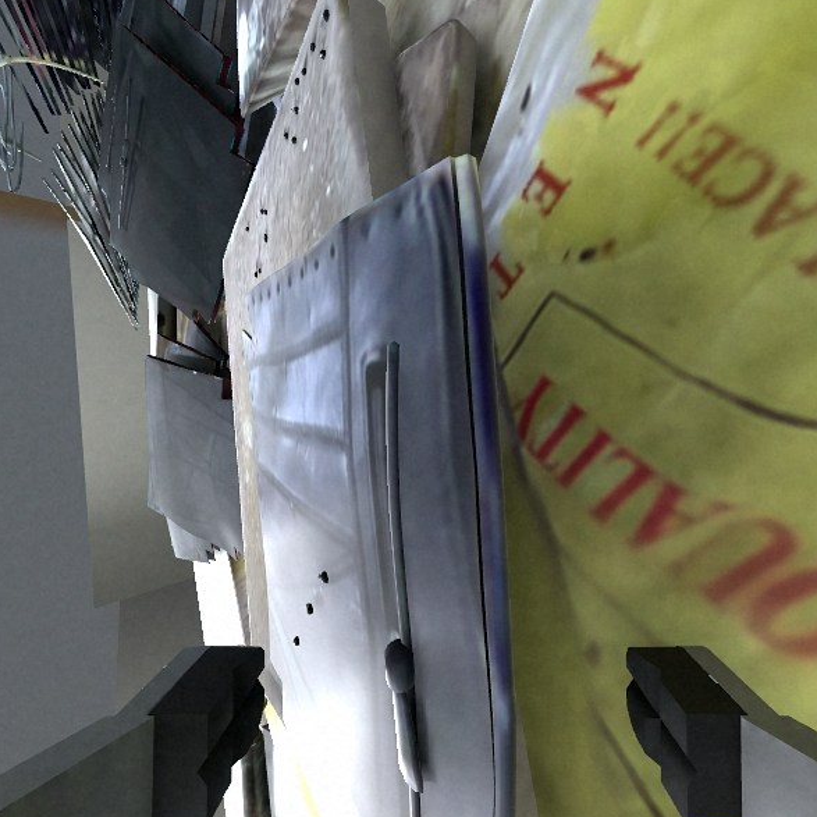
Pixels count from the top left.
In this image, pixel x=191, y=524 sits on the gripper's left.
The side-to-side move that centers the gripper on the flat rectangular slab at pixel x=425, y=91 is 0.007 metres left.
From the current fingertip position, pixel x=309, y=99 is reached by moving 0.062 metres left, 0.197 metres up and 0.084 metres forward.
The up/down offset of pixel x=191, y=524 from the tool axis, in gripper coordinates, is 0.093 metres down.
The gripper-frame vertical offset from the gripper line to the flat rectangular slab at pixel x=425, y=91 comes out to 0.176 metres up.
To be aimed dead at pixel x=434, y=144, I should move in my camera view up.
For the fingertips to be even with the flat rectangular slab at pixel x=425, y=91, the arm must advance 0.056 metres.
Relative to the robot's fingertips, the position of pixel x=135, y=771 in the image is lower.
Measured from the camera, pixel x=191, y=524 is 0.396 metres away.
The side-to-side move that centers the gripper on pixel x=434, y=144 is 0.003 metres left.
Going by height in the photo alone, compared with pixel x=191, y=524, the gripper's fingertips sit lower.
